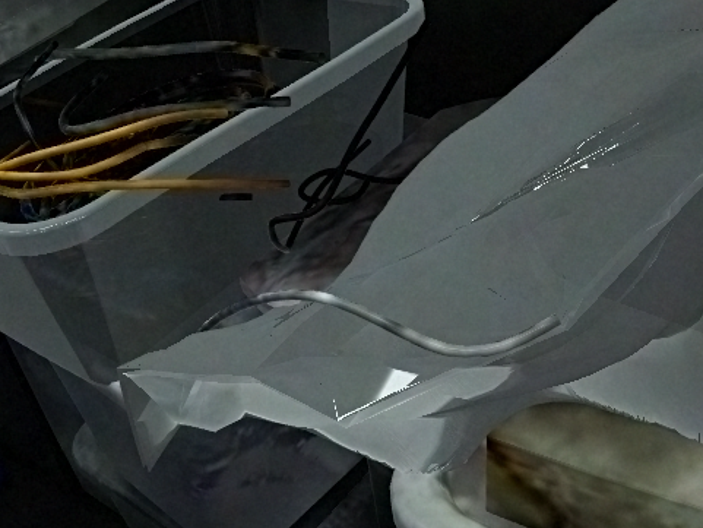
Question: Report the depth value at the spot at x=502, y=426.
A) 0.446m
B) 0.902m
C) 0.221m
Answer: A)

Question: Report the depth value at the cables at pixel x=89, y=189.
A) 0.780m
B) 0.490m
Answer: B)

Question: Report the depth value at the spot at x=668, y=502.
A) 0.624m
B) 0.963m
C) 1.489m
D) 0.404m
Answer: D)

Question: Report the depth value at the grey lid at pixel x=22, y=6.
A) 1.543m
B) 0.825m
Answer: B)

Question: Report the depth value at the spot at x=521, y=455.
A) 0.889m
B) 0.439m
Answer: B)

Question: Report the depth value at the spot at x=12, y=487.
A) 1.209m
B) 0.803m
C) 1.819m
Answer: A)

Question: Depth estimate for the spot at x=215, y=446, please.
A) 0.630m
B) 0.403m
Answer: A)

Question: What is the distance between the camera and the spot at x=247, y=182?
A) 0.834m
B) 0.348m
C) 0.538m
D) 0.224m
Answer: C)

